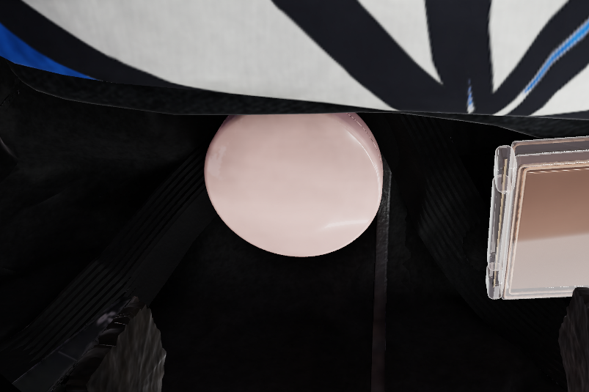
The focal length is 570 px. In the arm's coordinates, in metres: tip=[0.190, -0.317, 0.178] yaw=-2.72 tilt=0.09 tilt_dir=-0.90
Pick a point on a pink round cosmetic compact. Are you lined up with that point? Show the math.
Pink round cosmetic compact: pixel (260, 189)
Where the gripper would land: (374, 107)
Offset right in the image ≈ -0.037 m
Offset up in the image ≈ -0.021 m
Image right, in the arm's axes = (cos(yaw), sin(yaw)) = (cos(-2.72), sin(-2.72)) = (-0.912, -0.409)
Image up, in the arm's axes = (-sin(yaw), cos(yaw)) = (0.409, -0.912)
Move = offset right × image right + offset up × image up = -0.037 × (-0.912, -0.409) + (-0.021) × (0.409, -0.912) = (0.025, 0.034) m
New position = tip + move = (0.190, -0.317) + (0.025, 0.034) = (0.215, -0.283) m
Distance to move = √(0.025² + 0.034²) = 0.042 m
Lined up (within 0.02 m)? 0.042 ≥ 0.02, so no
